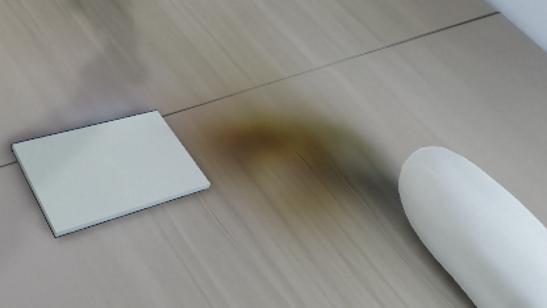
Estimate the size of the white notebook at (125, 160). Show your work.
Real size ≈ 21.3 cm
Endpoints: (31, 191), (180, 143)
Apparent size = √((180 − 31)² + (191 − 143)²) = 157 px
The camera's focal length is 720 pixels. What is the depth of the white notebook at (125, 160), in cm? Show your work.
Distance = focal length × real size / apparent size = 720 × 21.3 / 157 = 97.7 cm
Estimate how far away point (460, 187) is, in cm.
99.3
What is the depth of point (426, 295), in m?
0.98
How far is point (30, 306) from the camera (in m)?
0.80
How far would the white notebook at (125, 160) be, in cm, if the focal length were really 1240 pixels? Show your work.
Distance = focal length × real size / apparent size = 1240 × 21.3 / 157 = 168.2 cm
